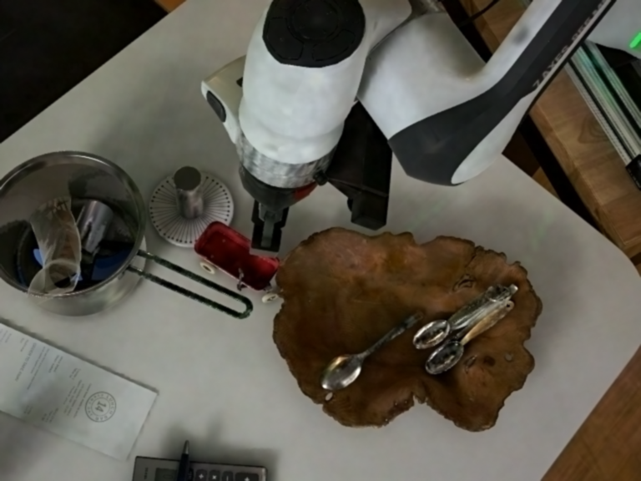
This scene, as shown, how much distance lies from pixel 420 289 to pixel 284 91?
456 millimetres

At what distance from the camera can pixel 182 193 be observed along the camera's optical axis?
35.56 inches

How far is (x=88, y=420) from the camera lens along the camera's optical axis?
875 mm

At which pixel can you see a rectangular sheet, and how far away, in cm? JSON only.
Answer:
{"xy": [49, 373], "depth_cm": 88.9}

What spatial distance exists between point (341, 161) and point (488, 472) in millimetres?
425

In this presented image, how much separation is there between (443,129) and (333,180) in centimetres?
14.9

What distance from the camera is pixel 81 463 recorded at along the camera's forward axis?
0.858 m

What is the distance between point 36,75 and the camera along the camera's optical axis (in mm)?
1276

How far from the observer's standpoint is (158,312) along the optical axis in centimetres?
93.1

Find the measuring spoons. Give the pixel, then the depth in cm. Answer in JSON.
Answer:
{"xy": [481, 316], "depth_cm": 92.8}

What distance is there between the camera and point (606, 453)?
1666 millimetres

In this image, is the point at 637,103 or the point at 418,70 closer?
the point at 418,70

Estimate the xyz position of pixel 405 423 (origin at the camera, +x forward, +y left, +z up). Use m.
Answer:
(0.910, -0.098, -0.211)

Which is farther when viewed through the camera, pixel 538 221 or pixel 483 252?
pixel 538 221

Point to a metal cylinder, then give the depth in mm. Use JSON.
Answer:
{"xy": [192, 189], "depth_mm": 898}

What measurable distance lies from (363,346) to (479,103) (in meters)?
0.427

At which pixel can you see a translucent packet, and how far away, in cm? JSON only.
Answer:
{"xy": [56, 239], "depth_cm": 87.5}

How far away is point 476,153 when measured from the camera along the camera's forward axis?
0.585 metres

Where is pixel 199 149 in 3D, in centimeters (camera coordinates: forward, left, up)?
(101.8, 15.6, 11.7)

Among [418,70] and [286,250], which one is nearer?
[418,70]

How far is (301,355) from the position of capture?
0.881 metres

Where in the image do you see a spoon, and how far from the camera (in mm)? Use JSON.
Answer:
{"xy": [345, 372], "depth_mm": 866}

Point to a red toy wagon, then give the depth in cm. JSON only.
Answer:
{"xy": [229, 245], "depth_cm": 94.4}
